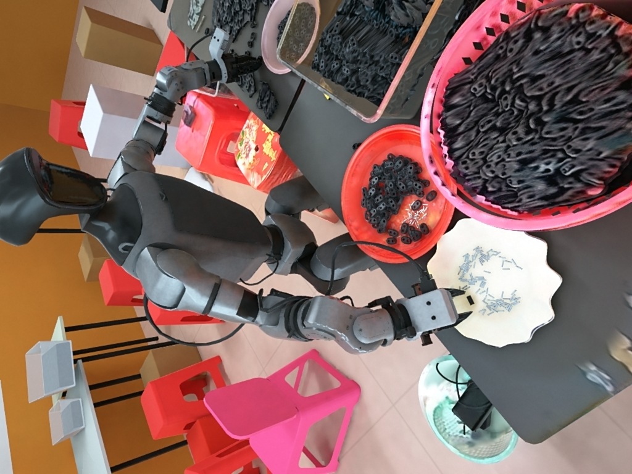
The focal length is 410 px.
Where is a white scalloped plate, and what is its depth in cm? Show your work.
Position in the image: (529, 287)
Endpoints: (427, 269), (551, 299)
Span in the image = sqrt((551 - 427)**2 + (299 - 269)**2) = 128 px
Actual span ~ 18.6 cm
Depth = focal length * actual span / span in the image = 410 * 18.6 / 128 = 59.6 cm
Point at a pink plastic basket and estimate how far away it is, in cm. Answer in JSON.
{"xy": [544, 222], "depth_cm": 49.0}
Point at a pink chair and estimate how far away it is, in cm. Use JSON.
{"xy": [281, 445], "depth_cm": 166.6}
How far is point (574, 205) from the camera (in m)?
0.524
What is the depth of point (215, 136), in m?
1.793
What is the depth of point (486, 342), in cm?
62.0
